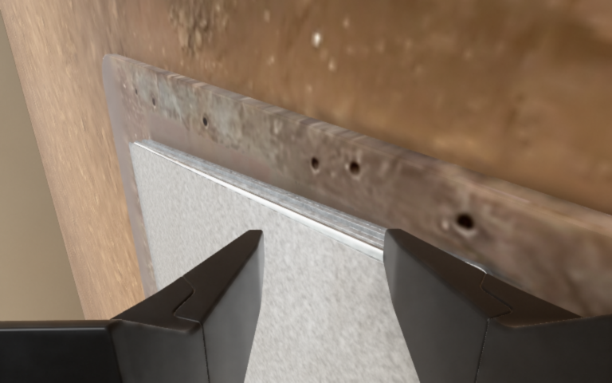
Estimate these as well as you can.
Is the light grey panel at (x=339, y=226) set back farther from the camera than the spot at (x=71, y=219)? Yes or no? no
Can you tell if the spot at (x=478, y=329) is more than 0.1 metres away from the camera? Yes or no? no
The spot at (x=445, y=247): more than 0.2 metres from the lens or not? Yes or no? no
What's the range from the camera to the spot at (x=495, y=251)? 0.116 metres, roughly.
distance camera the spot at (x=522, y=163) I'd say 0.113 metres.
